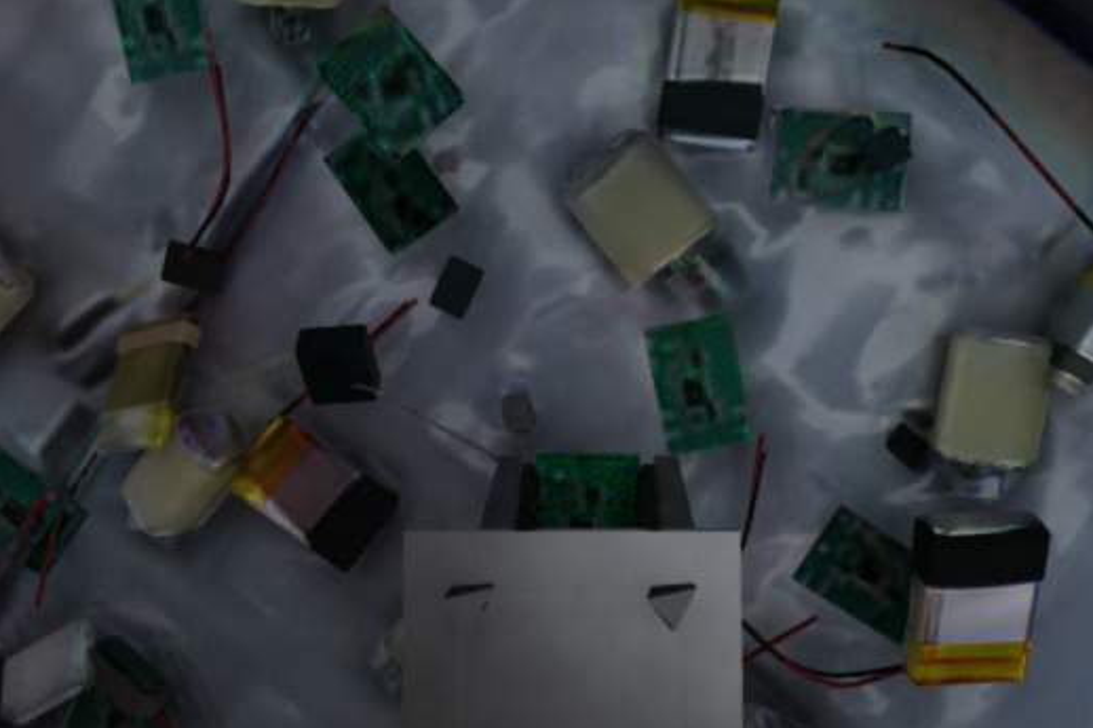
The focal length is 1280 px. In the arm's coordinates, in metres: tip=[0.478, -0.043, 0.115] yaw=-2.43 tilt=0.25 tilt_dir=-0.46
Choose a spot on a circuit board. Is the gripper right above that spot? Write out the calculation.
Circuit board: pixel (17, 530)
Where the gripper would land: (611, 461)
Gap right in the image ≈ -0.126 m
Gap up in the image ≈ -0.017 m
Image right, in the arm's axes = (cos(yaw), sin(yaw)) = (cos(-2.43), sin(-2.43)) = (-0.757, -0.653)
Image up, in the arm's axes = (-sin(yaw), cos(yaw)) = (0.653, -0.757)
Move = gap right * image right + gap up * image up = -0.126 * (-0.757, -0.653) + (-0.017) * (0.653, -0.757) = (0.084, 0.095) m
Target = tip + move = (0.478, -0.043) + (0.084, 0.095) = (0.562, 0.052) m
Distance to move = sqrt(0.084^2 + 0.095^2) = 0.127 m
Lined up (within 0.02 m)? 0.127 >= 0.02, so no
